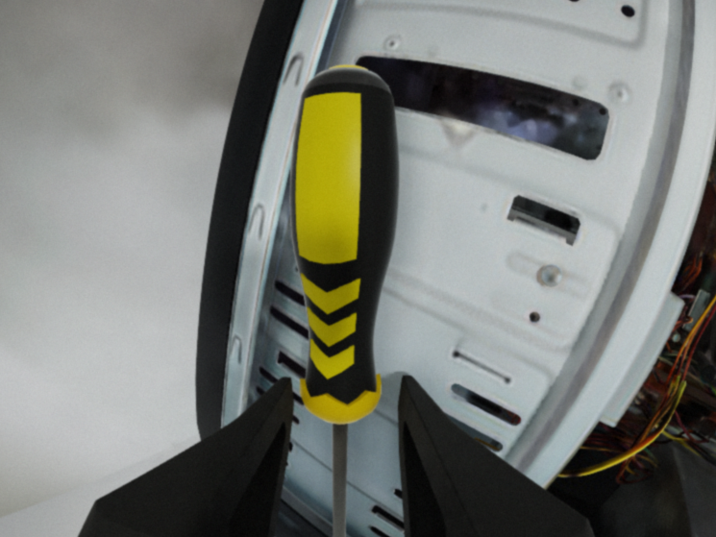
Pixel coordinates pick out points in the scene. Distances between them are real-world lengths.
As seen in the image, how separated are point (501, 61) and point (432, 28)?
0.025m

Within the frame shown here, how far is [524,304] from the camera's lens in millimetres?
89

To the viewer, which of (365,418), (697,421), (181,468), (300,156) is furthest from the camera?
(697,421)

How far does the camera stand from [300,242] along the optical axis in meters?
0.090

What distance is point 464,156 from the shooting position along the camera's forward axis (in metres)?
0.092

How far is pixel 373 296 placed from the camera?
0.096 m

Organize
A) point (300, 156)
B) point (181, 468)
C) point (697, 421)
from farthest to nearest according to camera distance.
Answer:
point (697, 421) > point (300, 156) > point (181, 468)

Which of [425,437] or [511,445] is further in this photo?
[511,445]

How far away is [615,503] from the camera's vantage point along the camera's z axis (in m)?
0.174

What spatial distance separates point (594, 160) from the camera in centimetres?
7.3

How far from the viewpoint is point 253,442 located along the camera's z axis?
6.9 cm

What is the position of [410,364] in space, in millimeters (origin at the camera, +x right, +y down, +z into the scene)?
(17, 31, 110)

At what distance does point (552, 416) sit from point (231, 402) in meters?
0.133

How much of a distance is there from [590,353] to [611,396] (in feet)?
0.043

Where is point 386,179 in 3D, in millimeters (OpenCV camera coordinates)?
(7, -22, 87)

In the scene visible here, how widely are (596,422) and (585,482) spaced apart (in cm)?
21.3

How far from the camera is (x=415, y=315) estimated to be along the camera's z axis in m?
0.107

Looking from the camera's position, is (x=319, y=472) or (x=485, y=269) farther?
(x=319, y=472)

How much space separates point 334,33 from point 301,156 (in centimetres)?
6.1

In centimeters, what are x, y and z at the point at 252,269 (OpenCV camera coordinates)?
(-3.9, 0.0, 12.9)

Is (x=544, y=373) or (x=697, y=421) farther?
(x=697, y=421)

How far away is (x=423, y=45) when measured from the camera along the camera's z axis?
0.306 ft

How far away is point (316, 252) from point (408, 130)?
1.84 inches
